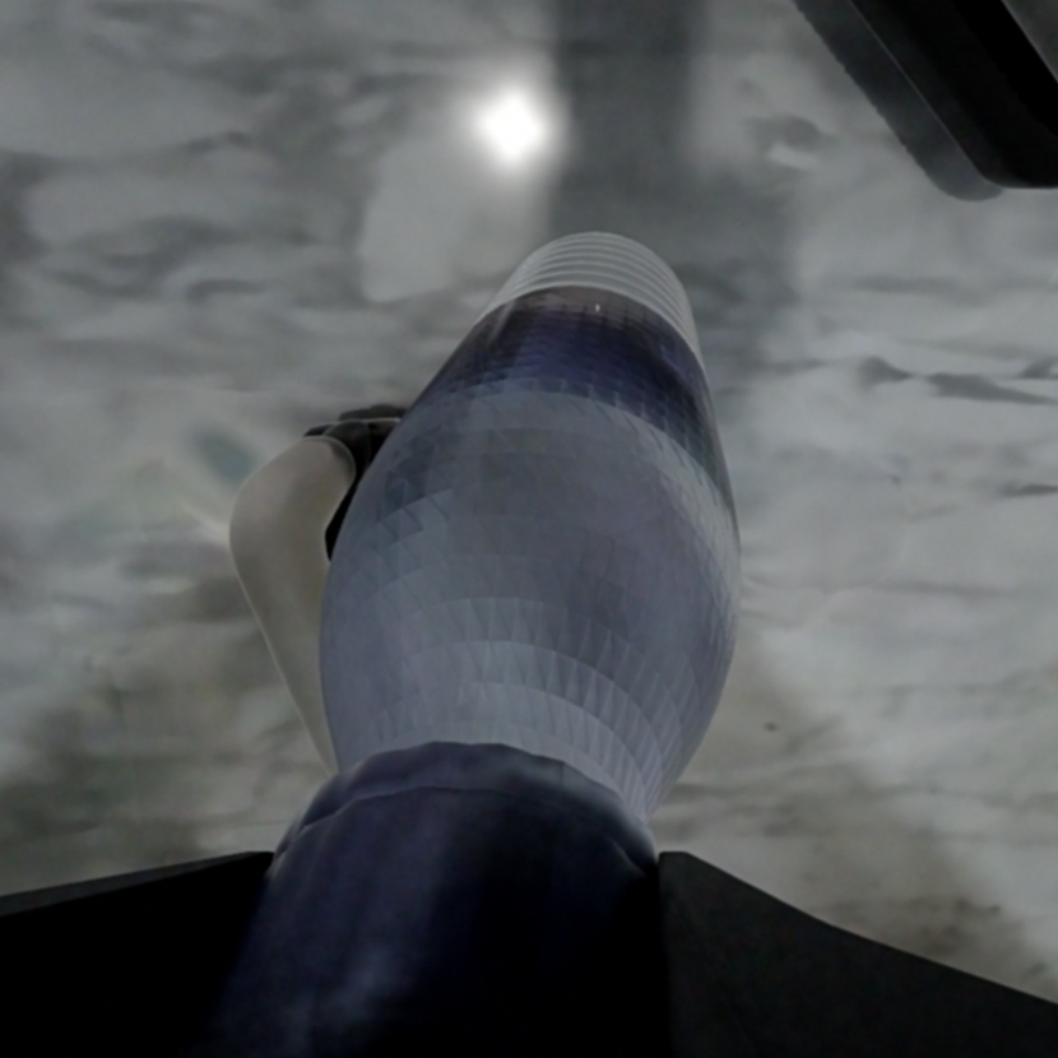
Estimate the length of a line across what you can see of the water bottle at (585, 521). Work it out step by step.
Actual size ≈ 5.0 cm
Edges: (359, 483), (740, 548)
Size in the image = √((740 - 359)² + (548 - 483)²) = 387 px
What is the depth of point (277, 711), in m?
0.447
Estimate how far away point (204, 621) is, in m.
0.427
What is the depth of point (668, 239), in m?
0.381
